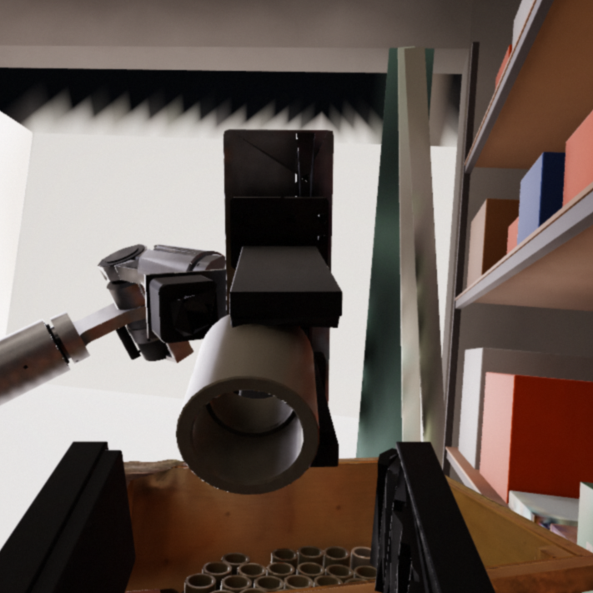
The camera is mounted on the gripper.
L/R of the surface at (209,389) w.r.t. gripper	left
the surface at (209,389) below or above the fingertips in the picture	above
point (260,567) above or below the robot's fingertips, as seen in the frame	below
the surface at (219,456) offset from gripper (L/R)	left 1 cm
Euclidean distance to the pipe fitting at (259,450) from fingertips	3 cm
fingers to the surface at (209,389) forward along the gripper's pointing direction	2 cm
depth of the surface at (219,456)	14 cm
